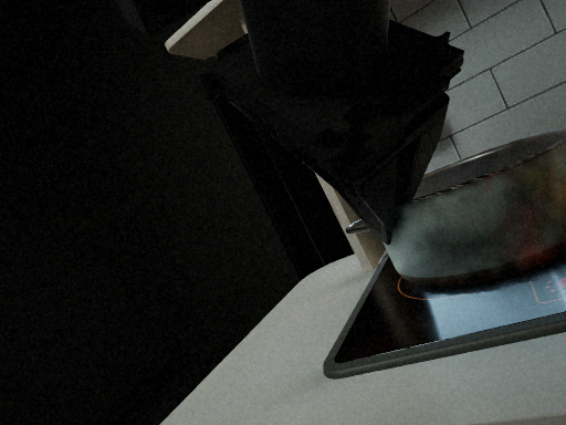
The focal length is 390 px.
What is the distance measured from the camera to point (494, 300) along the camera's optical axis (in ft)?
0.61

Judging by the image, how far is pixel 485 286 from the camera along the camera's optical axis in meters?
0.20

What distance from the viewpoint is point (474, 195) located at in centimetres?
18.2

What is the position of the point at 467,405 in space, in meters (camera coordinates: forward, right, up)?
(0.133, 0.063, -0.066)

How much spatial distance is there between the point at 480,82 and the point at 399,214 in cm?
20.2

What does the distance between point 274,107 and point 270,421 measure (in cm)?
14.3

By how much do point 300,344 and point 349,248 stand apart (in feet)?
3.24

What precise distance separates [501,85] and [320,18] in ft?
0.88

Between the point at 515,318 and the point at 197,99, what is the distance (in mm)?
1931

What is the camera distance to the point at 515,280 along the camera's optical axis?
0.19 meters

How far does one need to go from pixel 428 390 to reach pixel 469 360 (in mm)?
21

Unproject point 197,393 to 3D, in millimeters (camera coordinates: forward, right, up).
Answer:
(262, -57, -121)

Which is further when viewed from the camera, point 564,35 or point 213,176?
point 213,176

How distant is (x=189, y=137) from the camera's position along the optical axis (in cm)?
199.6

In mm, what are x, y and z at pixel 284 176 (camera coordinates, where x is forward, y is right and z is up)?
(1196, 5, 110)

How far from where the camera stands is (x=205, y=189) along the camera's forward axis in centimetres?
203.2

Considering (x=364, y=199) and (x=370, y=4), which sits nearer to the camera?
(x=370, y=4)

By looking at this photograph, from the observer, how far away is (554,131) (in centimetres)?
22.7

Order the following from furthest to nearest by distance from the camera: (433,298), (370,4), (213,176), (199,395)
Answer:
(213,176)
(199,395)
(433,298)
(370,4)

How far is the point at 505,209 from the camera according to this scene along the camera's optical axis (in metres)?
0.18

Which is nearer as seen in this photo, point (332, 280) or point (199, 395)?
point (199, 395)

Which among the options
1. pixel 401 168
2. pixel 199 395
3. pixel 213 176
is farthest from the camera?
pixel 213 176

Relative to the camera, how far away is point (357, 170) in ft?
0.49
